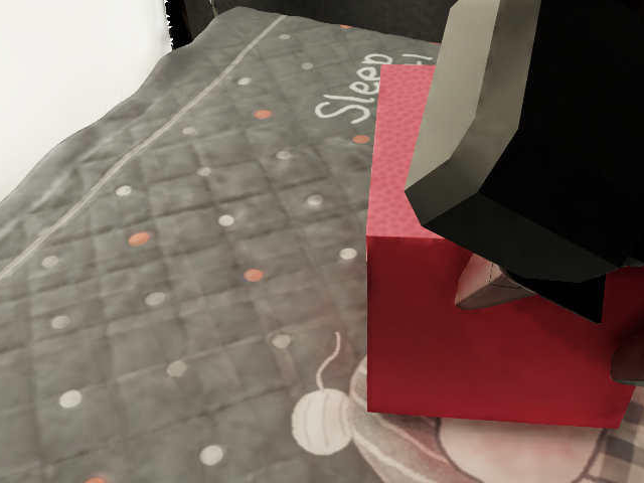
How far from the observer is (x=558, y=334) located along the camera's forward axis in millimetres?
261

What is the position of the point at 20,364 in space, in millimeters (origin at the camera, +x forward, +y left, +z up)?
(339, 136, -55)

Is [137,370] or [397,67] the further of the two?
[137,370]

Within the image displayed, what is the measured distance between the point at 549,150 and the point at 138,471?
227 mm

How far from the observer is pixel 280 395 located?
1.054 feet

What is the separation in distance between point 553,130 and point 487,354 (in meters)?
0.15

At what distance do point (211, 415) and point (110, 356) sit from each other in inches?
2.28

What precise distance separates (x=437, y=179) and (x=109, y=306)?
0.840 feet

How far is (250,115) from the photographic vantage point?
0.48m

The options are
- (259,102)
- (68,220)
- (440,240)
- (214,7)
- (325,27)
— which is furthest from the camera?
(214,7)

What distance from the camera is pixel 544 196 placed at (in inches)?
5.32

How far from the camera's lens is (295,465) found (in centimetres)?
29.8

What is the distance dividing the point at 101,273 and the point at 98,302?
1.9 cm

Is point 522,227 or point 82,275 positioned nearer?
point 522,227

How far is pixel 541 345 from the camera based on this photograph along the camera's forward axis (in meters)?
0.27

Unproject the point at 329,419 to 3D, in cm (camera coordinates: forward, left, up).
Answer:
(31.2, -0.3, -7.3)

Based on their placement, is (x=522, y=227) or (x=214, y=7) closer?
(x=522, y=227)

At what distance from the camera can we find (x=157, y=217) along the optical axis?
409mm

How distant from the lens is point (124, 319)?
1.164 ft

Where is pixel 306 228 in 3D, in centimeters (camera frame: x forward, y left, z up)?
(40.0, 0.8, 0.7)

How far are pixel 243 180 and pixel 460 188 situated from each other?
0.30 m

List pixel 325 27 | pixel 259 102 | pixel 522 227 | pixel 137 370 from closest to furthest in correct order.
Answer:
pixel 522 227 → pixel 137 370 → pixel 259 102 → pixel 325 27

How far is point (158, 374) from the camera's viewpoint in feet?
1.09
